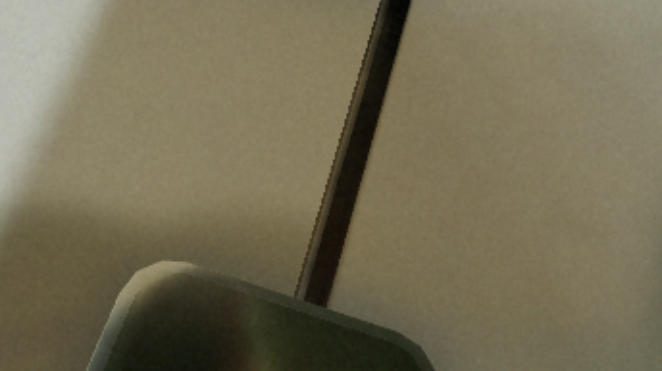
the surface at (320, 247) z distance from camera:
6.8 in.
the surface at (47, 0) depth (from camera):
7.5 in.
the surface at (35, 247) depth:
6.6 in.
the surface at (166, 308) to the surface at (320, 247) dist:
1.3 in.
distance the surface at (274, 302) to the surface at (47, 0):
3.1 in.
